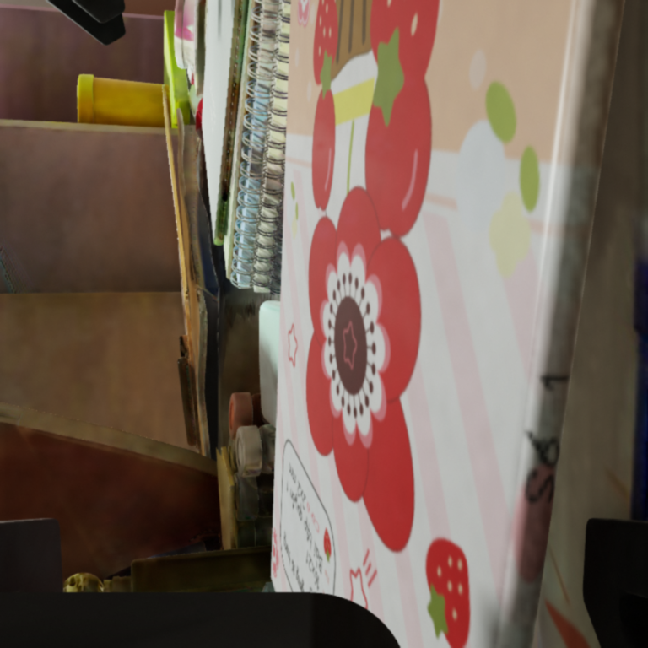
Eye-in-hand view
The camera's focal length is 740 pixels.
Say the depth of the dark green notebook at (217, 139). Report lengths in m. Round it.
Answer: 0.44
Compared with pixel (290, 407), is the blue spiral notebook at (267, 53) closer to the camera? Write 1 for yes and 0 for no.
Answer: 0
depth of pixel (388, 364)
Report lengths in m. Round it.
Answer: 0.14
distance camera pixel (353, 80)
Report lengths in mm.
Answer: 163
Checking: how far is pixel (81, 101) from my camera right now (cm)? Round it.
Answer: 79
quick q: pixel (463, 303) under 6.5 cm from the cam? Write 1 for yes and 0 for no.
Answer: 0
